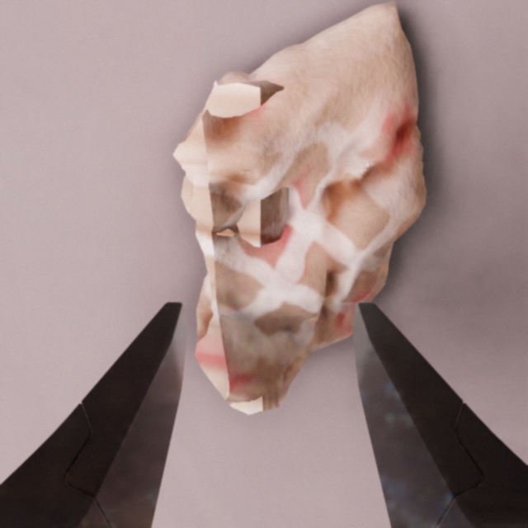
Is it a move to the right to line the TCP up with the spot at pixel column 176, row 257?
A: Yes
B: No
B
How far am I from the spot at pixel column 16, row 205, measured at the fingertips?
A: 93mm
B: 45mm
A
If you want to line up with the spot at pixel column 386, row 131, is it a left or a right move?
A: right
B: left
A
How far forward must the end effector still travel before its fingertips come level with the spot at pixel column 176, row 257?
A: 156mm
B: 20mm
C: 79mm
D: 40mm
D
